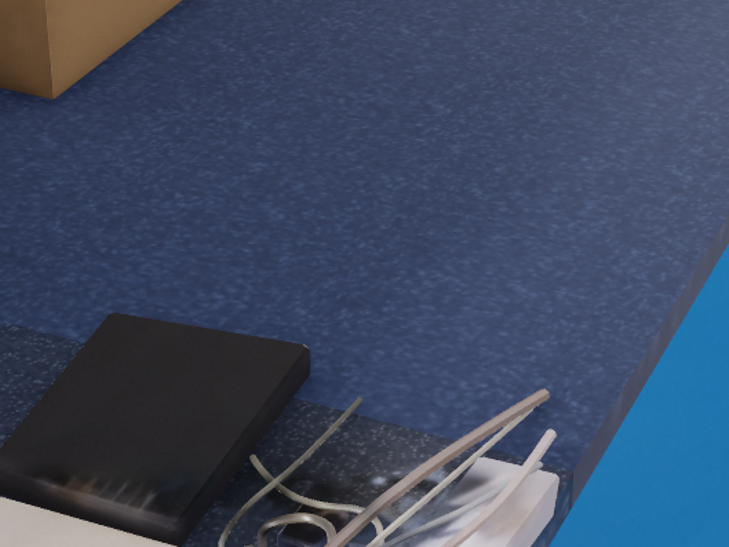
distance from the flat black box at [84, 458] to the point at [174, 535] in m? 0.08 m
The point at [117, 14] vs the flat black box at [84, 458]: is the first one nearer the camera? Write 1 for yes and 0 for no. 0
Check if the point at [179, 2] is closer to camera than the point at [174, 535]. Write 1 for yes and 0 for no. 0
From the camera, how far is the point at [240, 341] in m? 1.35 m
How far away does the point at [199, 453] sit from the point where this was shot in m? 1.26 m
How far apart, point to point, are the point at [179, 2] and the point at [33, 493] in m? 0.64 m
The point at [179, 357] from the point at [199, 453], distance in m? 0.09 m
